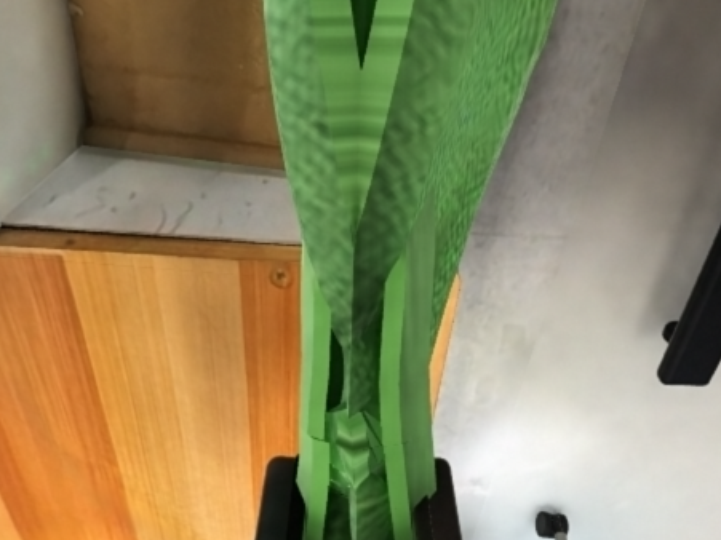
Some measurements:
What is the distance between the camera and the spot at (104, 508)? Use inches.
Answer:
It's 10.7 inches away.
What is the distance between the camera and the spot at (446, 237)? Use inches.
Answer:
It's 3.7 inches away.
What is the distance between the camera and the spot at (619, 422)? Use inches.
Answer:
It's 40.0 inches away.
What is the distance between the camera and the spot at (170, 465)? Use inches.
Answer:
It's 10.0 inches away.
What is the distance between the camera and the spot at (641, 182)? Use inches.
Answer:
It's 31.4 inches away.
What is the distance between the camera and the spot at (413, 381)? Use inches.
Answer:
It's 3.2 inches away.
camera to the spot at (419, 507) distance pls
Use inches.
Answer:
It's about 3.3 inches away.
